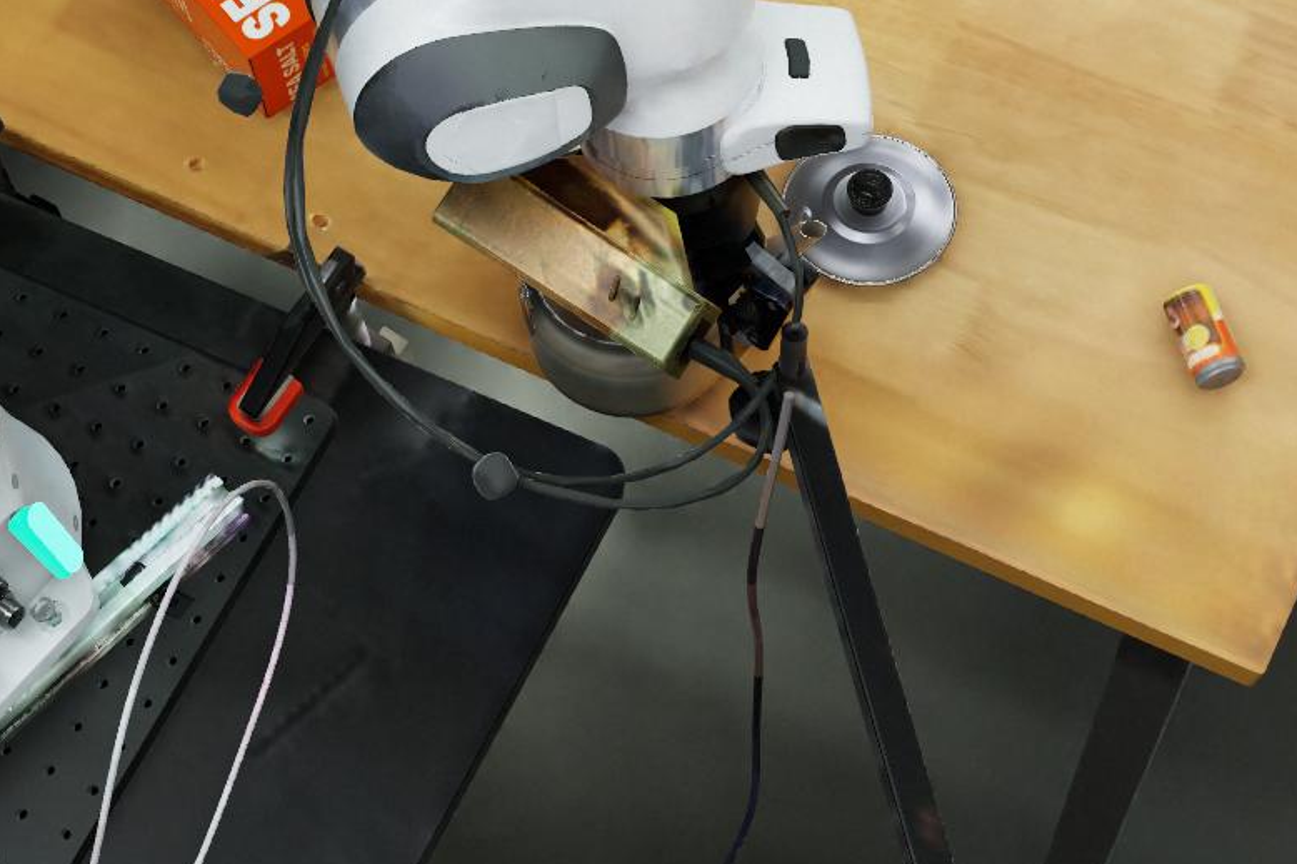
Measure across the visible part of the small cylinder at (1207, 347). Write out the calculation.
Real size ≈ 5.5 cm
Endpoints: (1181, 288), (1225, 385)
Size in pixels = √((1225 - 1181)² + (385 - 288)²) = 107 px
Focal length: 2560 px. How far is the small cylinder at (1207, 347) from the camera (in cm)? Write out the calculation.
Depth = focal length · real size / size in pixels = 2560 · 5.5 / 107 = 131.6 cm
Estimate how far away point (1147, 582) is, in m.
1.30
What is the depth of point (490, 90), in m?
1.00
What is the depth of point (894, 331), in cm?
136.2
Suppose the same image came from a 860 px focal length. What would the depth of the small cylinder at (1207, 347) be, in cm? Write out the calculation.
Depth = focal length · real size / size in pixels = 860 · 5.5 / 107 = 44.2 cm
